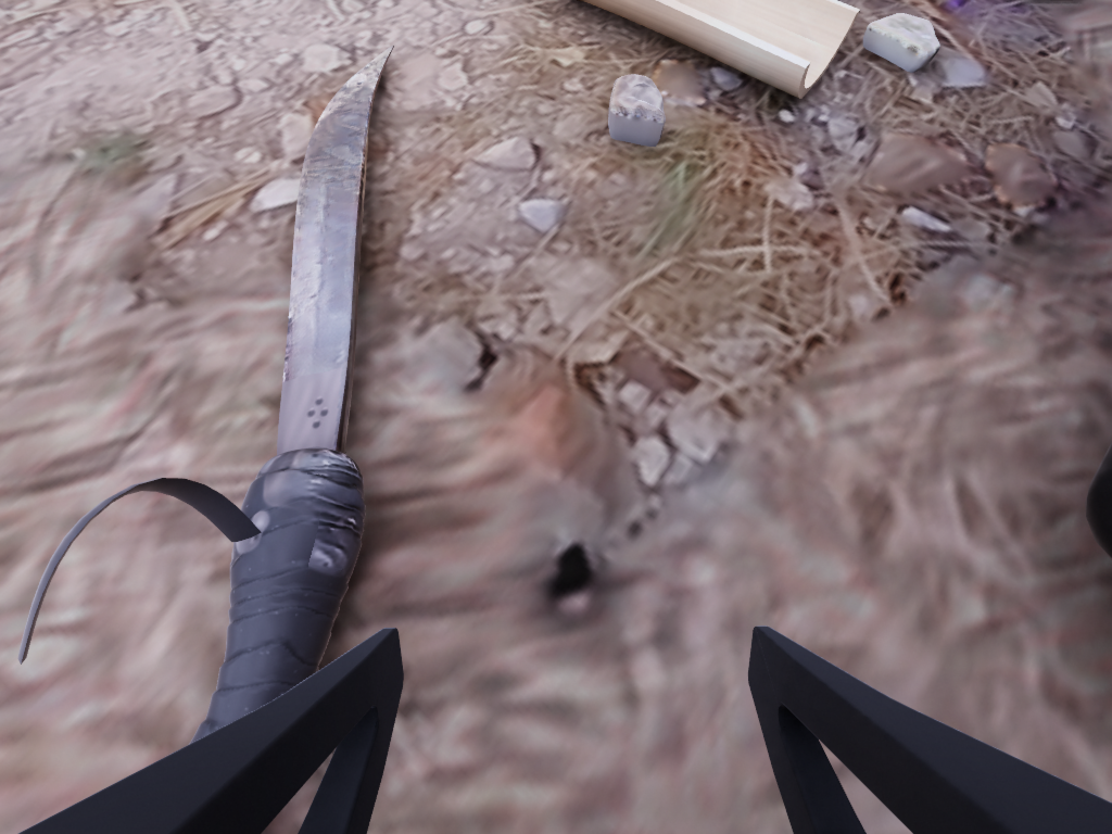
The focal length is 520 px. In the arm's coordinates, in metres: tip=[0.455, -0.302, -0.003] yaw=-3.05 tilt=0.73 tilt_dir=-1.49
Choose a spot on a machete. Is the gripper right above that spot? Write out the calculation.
Machete: pixel (285, 623)
Going straight down, the gripper lands at: (568, 653)
Offset right in the picture ≈ -0.093 m
Offset up in the picture ≈ 0.010 m
Picture right, in the arm's axes = (cos(yaw), sin(yaw)) = (cos(-3.05), sin(-3.05)) = (-0.996, -0.091)
Picture up, in the arm's axes = (-sin(yaw), cos(yaw)) = (0.091, -0.996)
Move = offset right × picture right + offset up × picture up = -0.093 × (-0.996, -0.091) + 0.010 × (0.091, -0.996) = (0.094, -0.001) m
Target = tip + move = (0.455, -0.302) + (0.094, -0.001) = (0.549, -0.303) m
Distance to move = √(0.094² + (-0.001)²) = 0.094 m
Lined up (within 0.02 m)? 0.094 ≥ 0.02, so no
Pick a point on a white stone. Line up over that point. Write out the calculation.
White stone: pixel (914, 42)
Going straight down, the gripper lands at: (568, 653)
Offset right in the picture ≈ 0.223 m
Offset up in the picture ≈ 0.349 m
Picture right, in the arm's axes = (cos(yaw), sin(yaw)) = (cos(-3.05), sin(-3.05)) = (-0.996, -0.091)
Picture up, in the arm's axes = (-sin(yaw), cos(yaw)) = (0.091, -0.996)
Move = offset right × picture right + offset up × picture up = 0.223 × (-0.996, -0.091) + 0.349 × (0.091, -0.996) = (-0.190, -0.368) m
Target = tip + move = (0.455, -0.302) + (-0.190, -0.368) = (0.265, -0.670) m
Distance to move = √((-0.190)² + (-0.368)²) = 0.414 m
Lined up before moving (within 0.02 m)? 0.414 ≥ 0.02, so no
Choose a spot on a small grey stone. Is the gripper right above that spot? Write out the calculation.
Small grey stone: pixel (637, 106)
Going straight down, the gripper lands at: (568, 653)
Offset right in the picture ≈ 0.043 m
Offset up in the picture ≈ 0.278 m
Picture right, in the arm's axes = (cos(yaw), sin(yaw)) = (cos(-3.05), sin(-3.05)) = (-0.996, -0.091)
Picture up, in the arm's axes = (-sin(yaw), cos(yaw)) = (0.091, -0.996)
Move = offset right × picture right + offset up × picture up = 0.043 × (-0.996, -0.091) + 0.278 × (0.091, -0.996) = (-0.018, -0.281) m
Target = tip + move = (0.455, -0.302) + (-0.018, -0.281) = (0.437, -0.583) m
Distance to move = √((-0.018)² + (-0.281)²) = 0.282 m
Lined up (within 0.02 m)? 0.282 ≥ 0.02, so no
